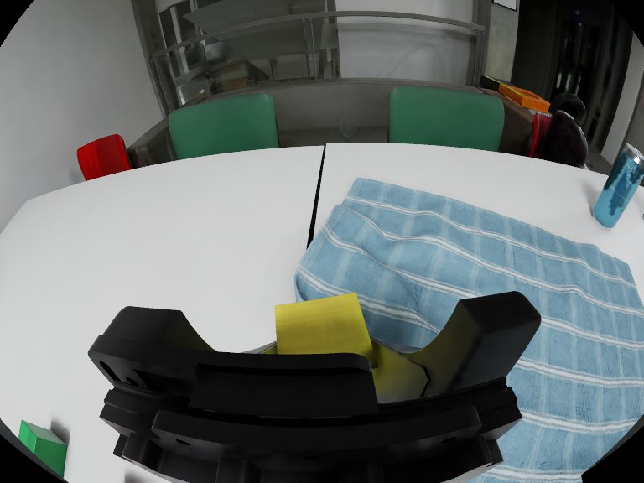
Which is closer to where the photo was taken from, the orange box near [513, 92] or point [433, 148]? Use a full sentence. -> Between the orange box near [513, 92] and point [433, 148], the lens is nearest to point [433, 148].
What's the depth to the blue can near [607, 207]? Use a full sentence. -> The depth of the blue can near [607, 207] is 0.268 m.
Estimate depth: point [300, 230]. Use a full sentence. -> Point [300, 230] sits 0.340 m from the camera.
